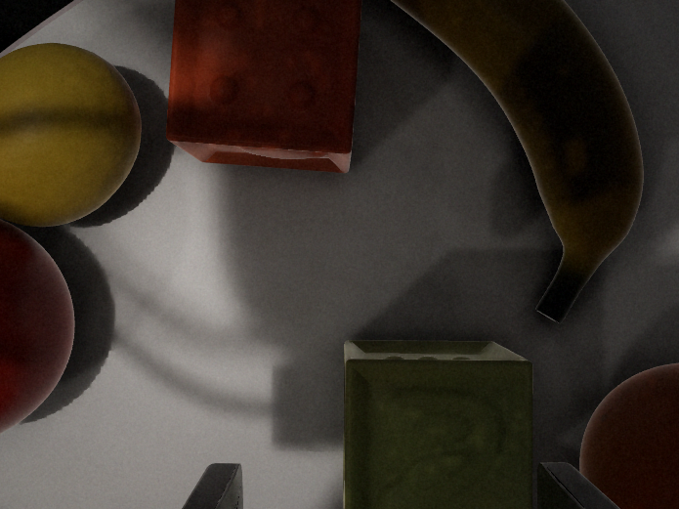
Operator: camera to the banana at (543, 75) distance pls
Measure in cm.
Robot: 23.6 cm
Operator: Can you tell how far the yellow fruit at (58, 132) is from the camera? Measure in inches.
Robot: 8.5 in
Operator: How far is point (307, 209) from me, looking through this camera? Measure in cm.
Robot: 27.1 cm
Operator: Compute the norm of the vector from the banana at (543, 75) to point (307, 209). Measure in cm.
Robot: 9.2 cm
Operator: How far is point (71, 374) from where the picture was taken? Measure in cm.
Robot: 27.0 cm
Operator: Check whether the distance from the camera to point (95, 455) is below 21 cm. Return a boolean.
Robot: false
